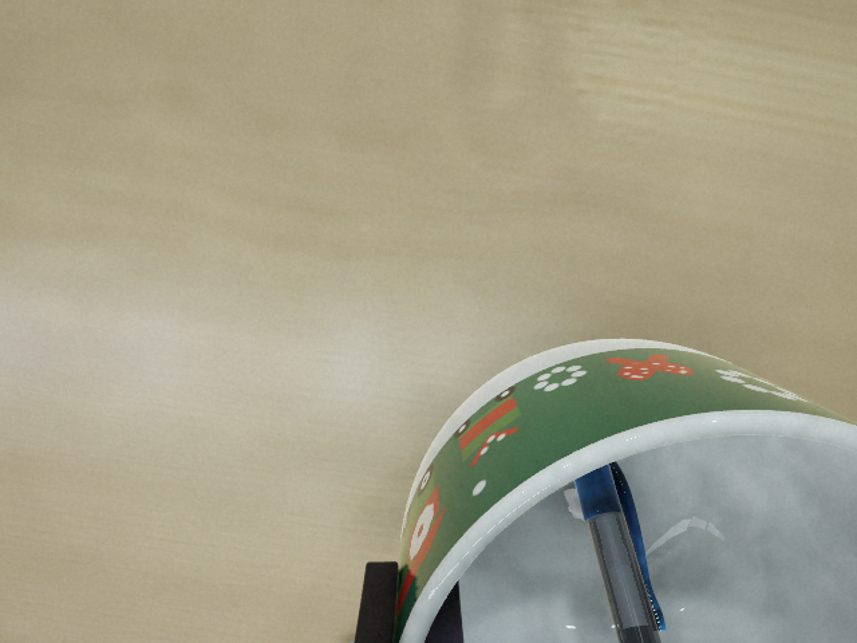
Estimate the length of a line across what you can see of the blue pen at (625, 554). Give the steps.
Actual size ≈ 1.3 cm
Opposite edges: (598, 563), (645, 549)
Size in pixels = √((645 − 598)² + (563 − 549)²) = 49 px
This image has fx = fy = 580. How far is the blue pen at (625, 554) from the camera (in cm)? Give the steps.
Depth = focal length × actual size / size in pixels = 580 × 1.3 / 49 = 15.4 cm
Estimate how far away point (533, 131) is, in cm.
19.1
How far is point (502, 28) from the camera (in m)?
0.18
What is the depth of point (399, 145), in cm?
19.3
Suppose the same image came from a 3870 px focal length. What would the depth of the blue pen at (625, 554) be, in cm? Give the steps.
Depth = focal length × actual size / size in pixels = 3870 × 1.3 / 49 = 102.7 cm
